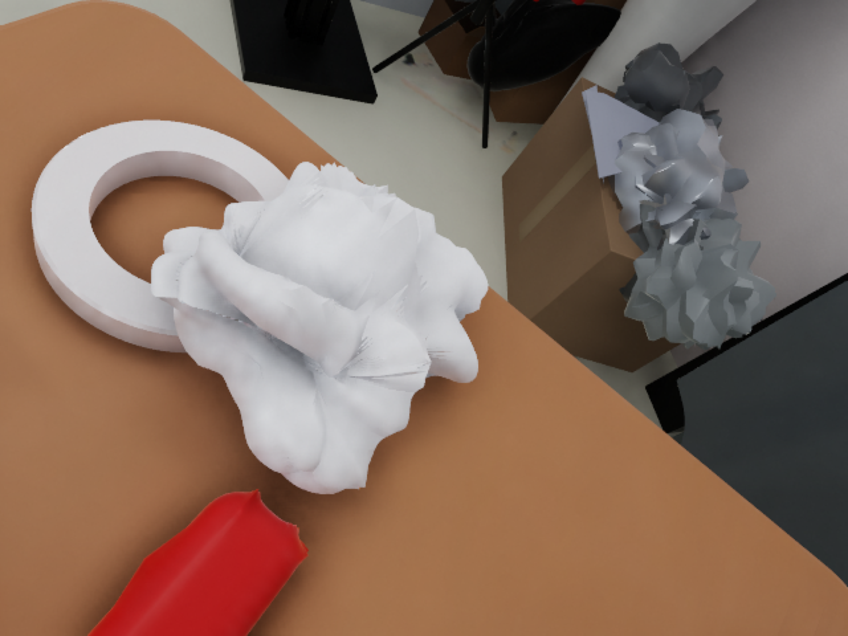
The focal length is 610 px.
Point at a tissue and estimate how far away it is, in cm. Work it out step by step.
Pixel: (335, 260)
Endpoints: (263, 201), (407, 423)
Size in pixels = sqrt((407 - 263)**2 + (423 - 201)**2) = 265 px
Real size ~ 6.5 cm
Depth = focal length * real size / size in pixels = 610 * 6.5 / 265 = 15.0 cm
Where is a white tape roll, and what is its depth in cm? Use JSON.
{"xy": [231, 159], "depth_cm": 20.2}
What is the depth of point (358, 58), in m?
1.436
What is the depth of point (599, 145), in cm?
109.0
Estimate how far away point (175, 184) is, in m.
0.203
